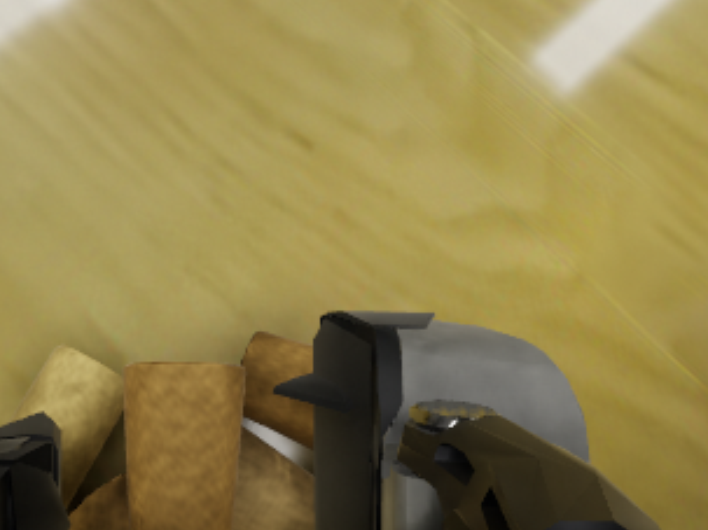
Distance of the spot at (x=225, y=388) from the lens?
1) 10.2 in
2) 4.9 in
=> 2
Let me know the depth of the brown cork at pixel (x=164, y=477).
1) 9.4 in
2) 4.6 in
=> 2
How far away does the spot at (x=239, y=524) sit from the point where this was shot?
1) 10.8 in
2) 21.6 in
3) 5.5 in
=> 3
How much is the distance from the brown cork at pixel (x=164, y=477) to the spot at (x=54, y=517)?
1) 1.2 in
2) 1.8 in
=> 1
